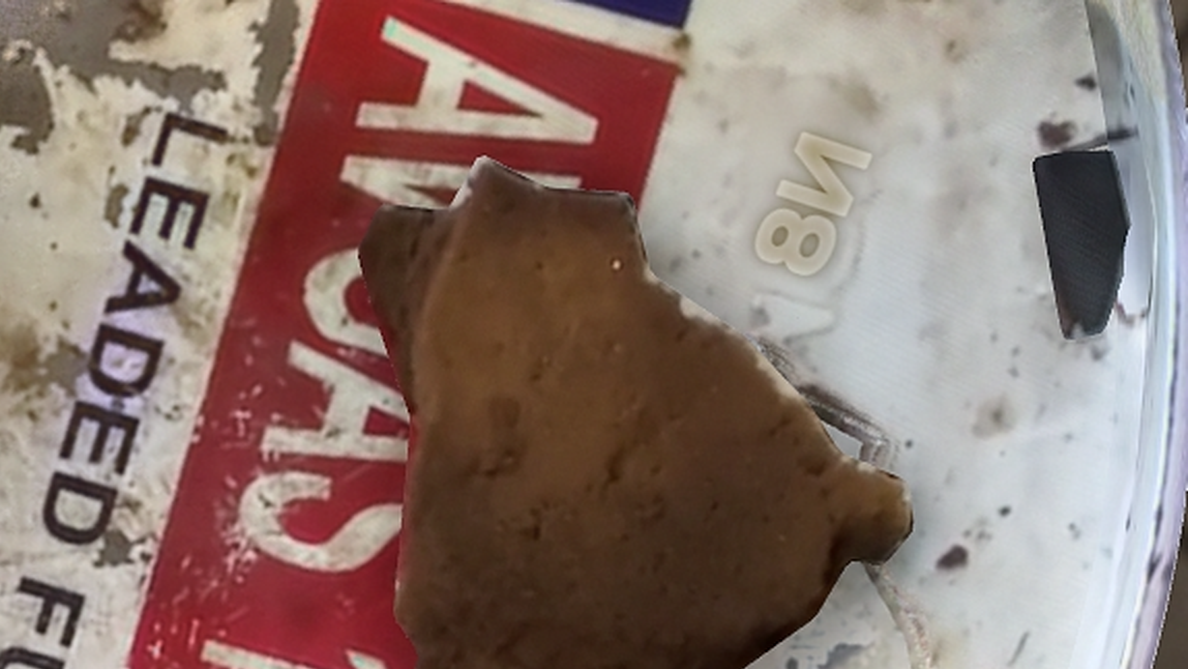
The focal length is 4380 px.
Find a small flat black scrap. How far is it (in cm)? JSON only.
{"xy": [1091, 268], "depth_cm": 75.7}
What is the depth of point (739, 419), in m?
0.74
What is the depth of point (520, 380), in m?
0.74
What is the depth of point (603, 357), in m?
0.74
